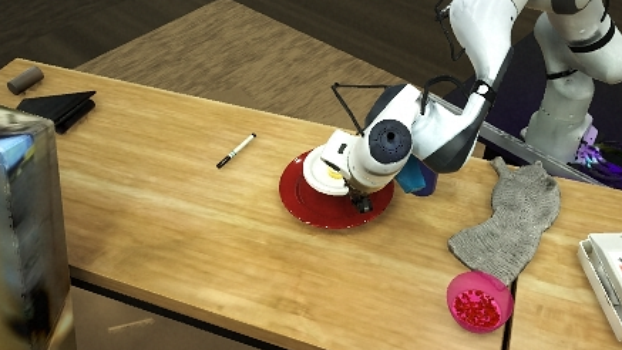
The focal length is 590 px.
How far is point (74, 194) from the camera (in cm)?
135.8
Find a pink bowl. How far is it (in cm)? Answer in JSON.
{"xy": [476, 283], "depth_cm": 112.8}
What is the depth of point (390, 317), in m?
1.097
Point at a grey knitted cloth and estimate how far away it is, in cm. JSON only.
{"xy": [514, 231], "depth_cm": 122.1}
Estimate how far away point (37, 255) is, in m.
1.057
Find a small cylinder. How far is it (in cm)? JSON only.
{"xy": [30, 81], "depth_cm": 166.2}
